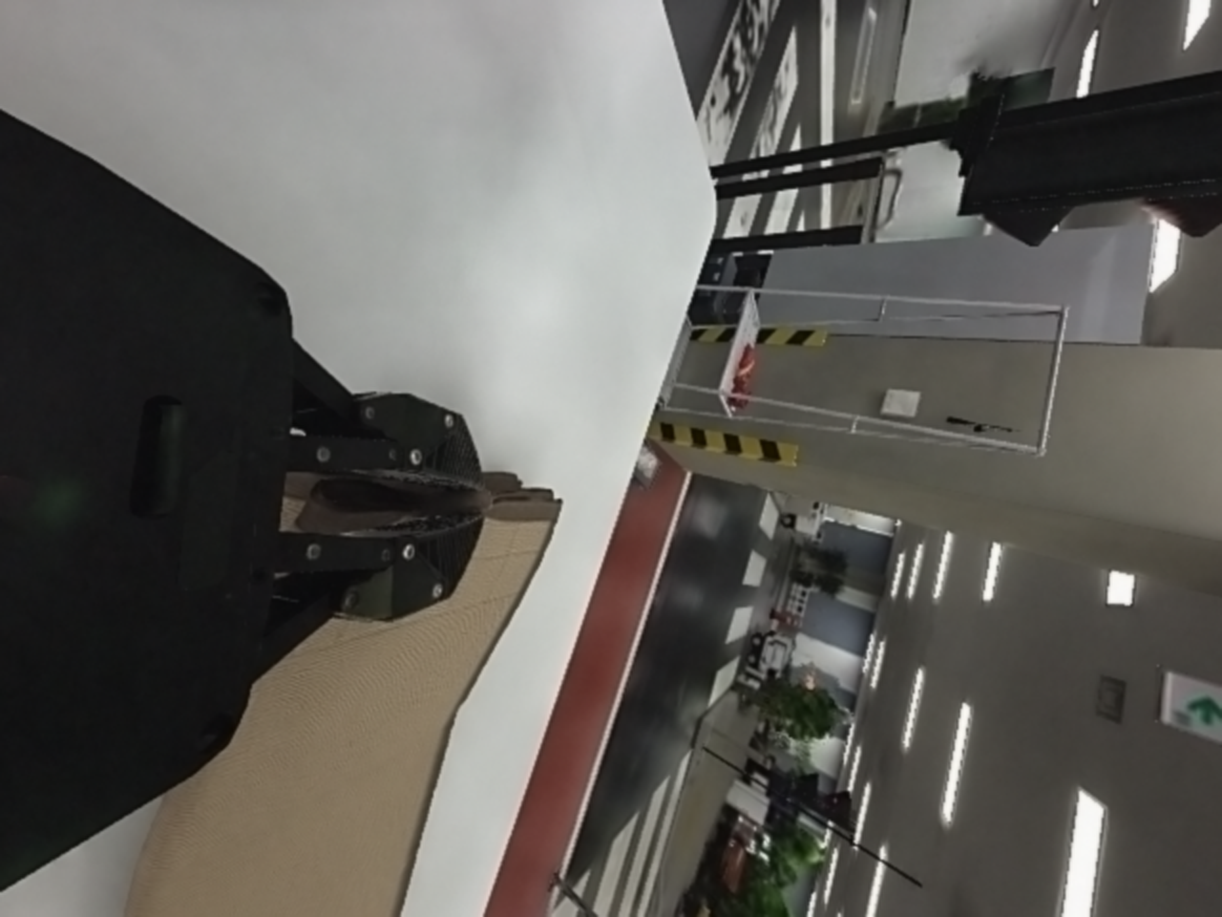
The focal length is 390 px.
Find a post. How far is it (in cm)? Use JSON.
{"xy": [732, 245], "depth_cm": 180.5}
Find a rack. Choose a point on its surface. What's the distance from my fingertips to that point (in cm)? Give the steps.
Where the fingertips would meet: at (470, 503), depth ≈ 19.8 cm
Rack: at (743, 333), depth ≈ 188.1 cm
Ahead = object depth - fingertip depth = 188.1 - 19.8 = 168.3 cm
Right of the fingertips ≈ 70.9 cm
Down from the fingertips ≈ -62.4 cm
Straight-line distance = √(ahead² + right² + down²) = √(168.3² + 70.9² + (-62.4)²) = 193.0 cm
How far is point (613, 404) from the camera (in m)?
0.449
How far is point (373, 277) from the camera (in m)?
0.219
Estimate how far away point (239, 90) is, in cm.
16.3
